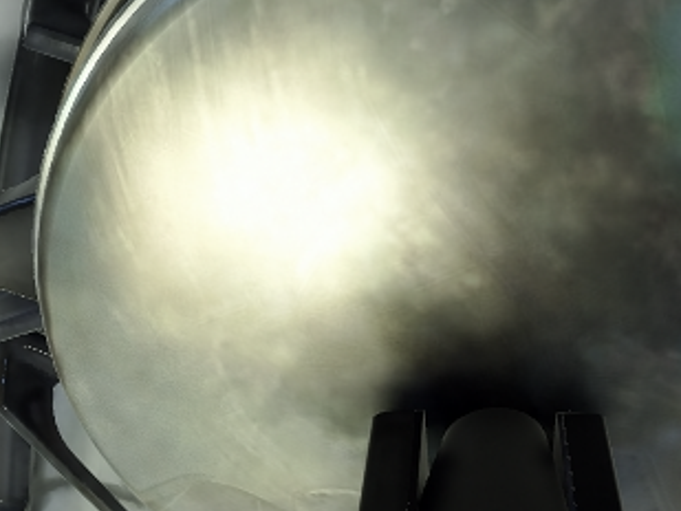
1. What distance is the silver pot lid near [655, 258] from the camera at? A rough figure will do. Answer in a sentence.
The estimated depth of the silver pot lid near [655, 258] from the camera is 3 in.
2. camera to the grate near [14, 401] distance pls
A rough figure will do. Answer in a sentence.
The grate near [14, 401] is at a depth of 9 in.
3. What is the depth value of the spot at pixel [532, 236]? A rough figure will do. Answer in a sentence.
The photo places the spot at pixel [532, 236] at a depth of 3 in.
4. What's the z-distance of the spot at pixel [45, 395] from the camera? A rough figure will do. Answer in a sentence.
The camera sees the spot at pixel [45, 395] at a depth of 10 in.
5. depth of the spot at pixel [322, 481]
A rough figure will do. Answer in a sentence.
Looking through the camera, the spot at pixel [322, 481] is about 4 in away.
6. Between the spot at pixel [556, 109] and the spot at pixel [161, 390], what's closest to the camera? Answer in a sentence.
Of the spot at pixel [161, 390] and the spot at pixel [556, 109], the one nearer the lens is the spot at pixel [556, 109].
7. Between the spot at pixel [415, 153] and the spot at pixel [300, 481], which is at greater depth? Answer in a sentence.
Out of the spot at pixel [415, 153] and the spot at pixel [300, 481], the one further from the camera is the spot at pixel [300, 481].
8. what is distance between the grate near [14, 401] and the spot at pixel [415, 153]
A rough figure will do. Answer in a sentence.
distance from the grate near [14, 401] to the spot at pixel [415, 153] is roughly 8 in
